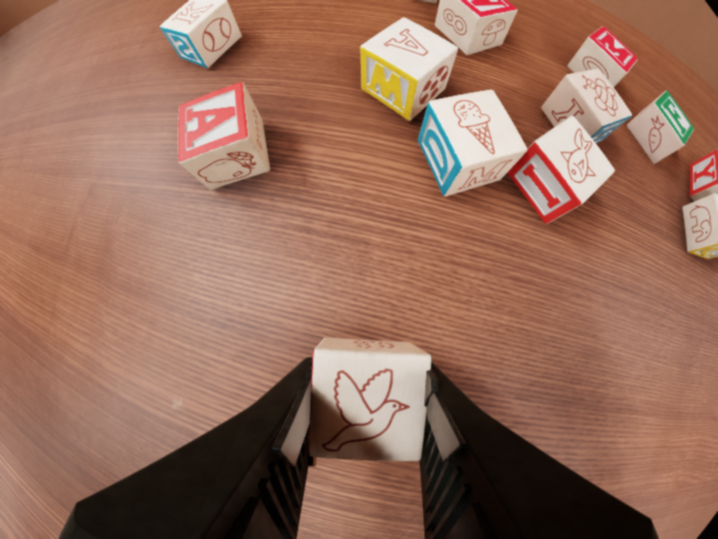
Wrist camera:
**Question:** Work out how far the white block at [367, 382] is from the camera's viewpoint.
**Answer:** Roughly 77 mm

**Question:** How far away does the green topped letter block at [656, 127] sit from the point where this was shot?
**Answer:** Roughly 117 mm

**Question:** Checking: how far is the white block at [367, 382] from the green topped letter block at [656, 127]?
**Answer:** Roughly 206 mm

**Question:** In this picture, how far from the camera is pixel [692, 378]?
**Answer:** Roughly 115 mm

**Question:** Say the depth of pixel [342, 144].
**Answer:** Roughly 138 mm

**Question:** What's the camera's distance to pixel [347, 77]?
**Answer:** Roughly 144 mm

